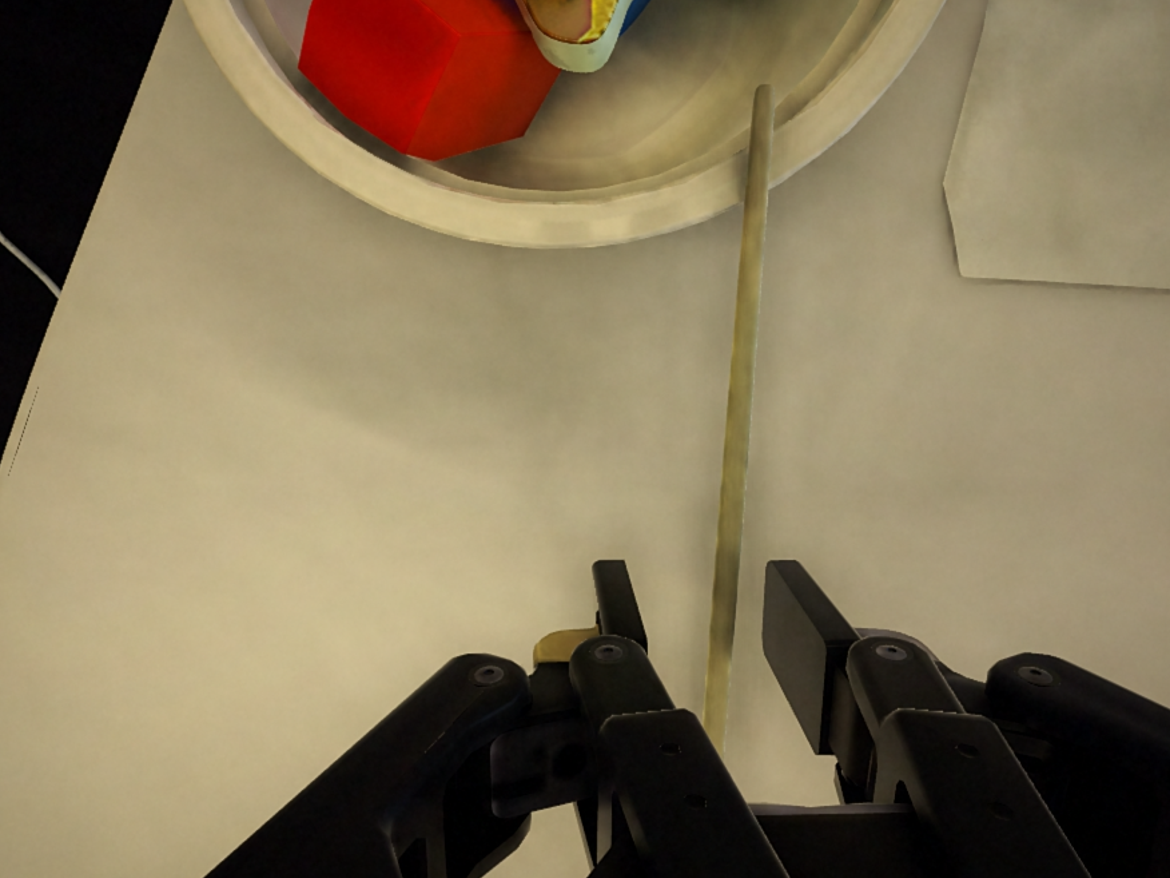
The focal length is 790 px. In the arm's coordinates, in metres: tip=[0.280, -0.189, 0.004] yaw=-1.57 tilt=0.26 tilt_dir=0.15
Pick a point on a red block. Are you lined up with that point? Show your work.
Red block: pixel (462, 74)
Where the gripper would land: (671, 569)
Offset right in the picture ~ -0.046 m
Offset up in the picture ~ 0.102 m
Picture right, in the arm's axes = (cos(yaw), sin(yaw)) = (cos(-1.57), sin(-1.57)) = (0.001, -1.000)
Picture up, in the arm's axes = (-sin(yaw), cos(yaw)) = (1.000, 0.001)
Move = offset right * picture right + offset up * picture up = -0.046 * (0.001, -1.000) + 0.102 * (1.000, 0.001) = (0.102, 0.046) m
Target = tip + move = (0.280, -0.189) + (0.102, 0.046) = (0.382, -0.143) m
Length of the move = sqrt(0.102**2 + 0.046**2) = 0.112 m
Lined up (within 0.02 m)? 0.112 >= 0.02, so no
